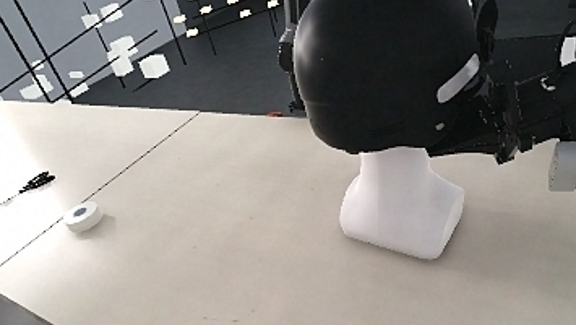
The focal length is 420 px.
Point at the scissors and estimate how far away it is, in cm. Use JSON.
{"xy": [33, 182], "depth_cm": 110.3}
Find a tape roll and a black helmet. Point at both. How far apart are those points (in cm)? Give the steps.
Tape roll: pixel (80, 215), depth ≈ 90.7 cm
Black helmet: pixel (404, 5), depth ≈ 40.1 cm
Offset across the image ≈ 59.7 cm
Depth offset = 90.7 - 40.1 = 50.6 cm
Distance = √(offset across the image² + depth offset²) = √(59.7² + 50.6²) = 78.3 cm
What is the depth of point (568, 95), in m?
0.409
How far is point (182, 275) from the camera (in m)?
0.693
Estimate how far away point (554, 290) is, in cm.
51.2
